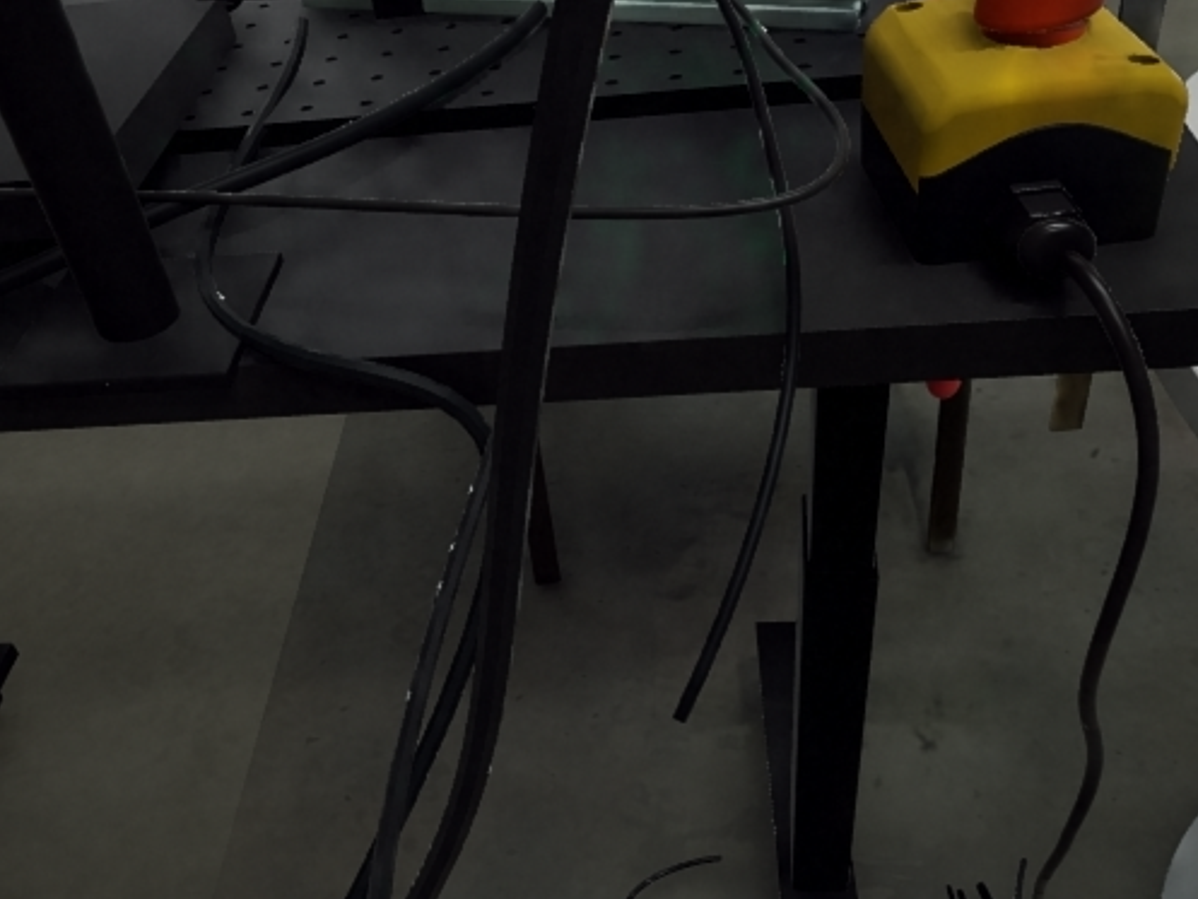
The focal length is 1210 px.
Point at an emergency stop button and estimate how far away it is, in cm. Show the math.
Pixel: (1030, 143)
Endpoints: (862, 72), (1175, 72)
Apparent size = 1175 − 862 = 313 px
Physical size ≈ 9.5 cm
Depth = focal length × physical size / apparent size = 1210 × 9.5 / 313 = 36.7 cm
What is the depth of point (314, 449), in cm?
179.0
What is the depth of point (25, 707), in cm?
146.4
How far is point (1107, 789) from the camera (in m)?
1.222
